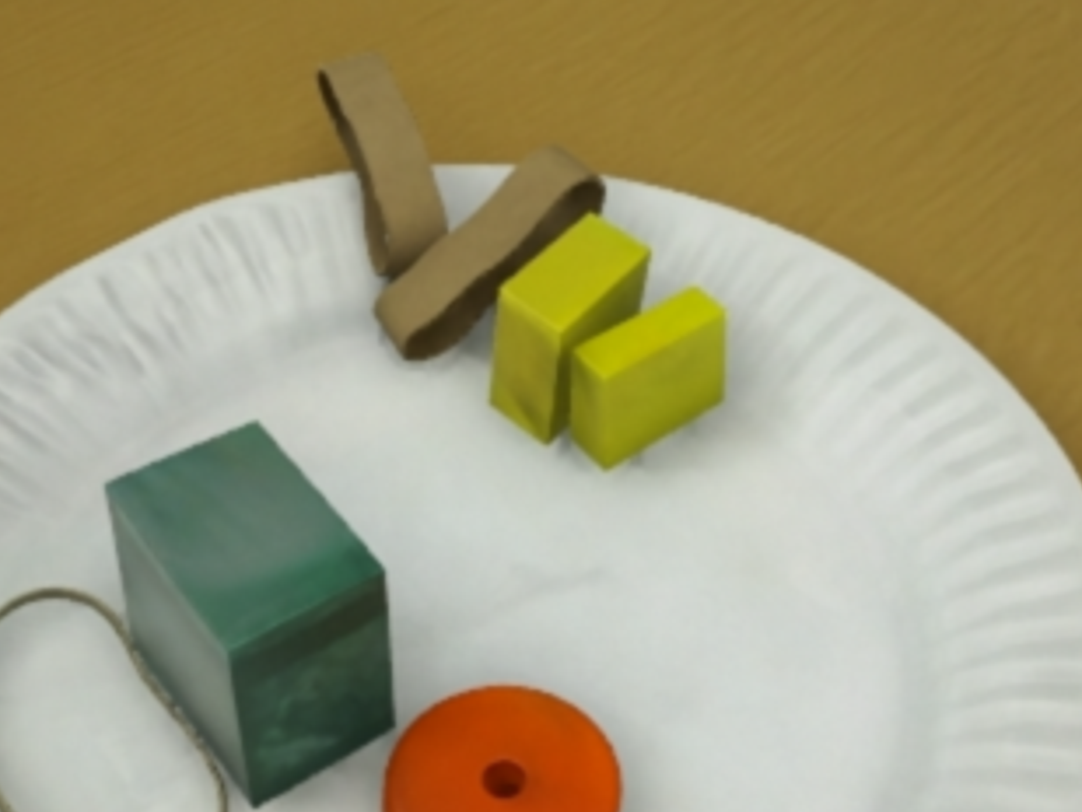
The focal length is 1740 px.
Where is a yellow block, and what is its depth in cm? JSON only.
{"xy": [597, 295], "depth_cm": 31.5}
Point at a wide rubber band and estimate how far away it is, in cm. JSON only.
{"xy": [523, 215], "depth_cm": 34.3}
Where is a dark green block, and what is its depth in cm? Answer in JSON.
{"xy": [208, 544], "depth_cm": 26.3}
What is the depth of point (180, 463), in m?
0.275
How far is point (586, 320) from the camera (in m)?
0.315
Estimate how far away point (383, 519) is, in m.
0.321
